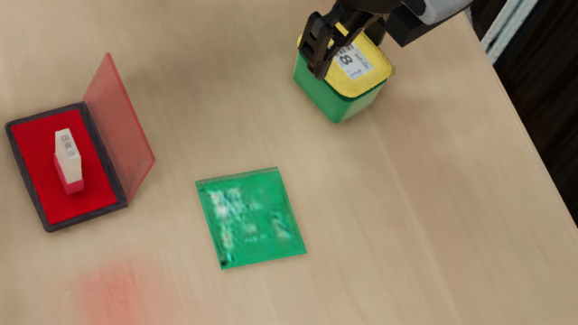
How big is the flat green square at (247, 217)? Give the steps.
Physical size ≈ 9.0 cm
Opposite edges: (208, 230), (290, 205)
Size in the image = √((290 - 208)² + (230 - 205)²) = 86 px
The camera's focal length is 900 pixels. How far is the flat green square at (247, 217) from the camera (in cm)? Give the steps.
Distance from the camera = focal length × physical size / size in the image = 900 × 9.0 / 86 = 94.2 cm
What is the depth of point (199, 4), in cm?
102.7
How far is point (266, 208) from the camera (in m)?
0.911
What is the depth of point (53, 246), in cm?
85.4
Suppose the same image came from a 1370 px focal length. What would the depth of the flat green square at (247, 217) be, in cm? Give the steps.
Distance from the camera = focal length × physical size / size in the image = 1370 × 9.0 / 86 = 143.4 cm
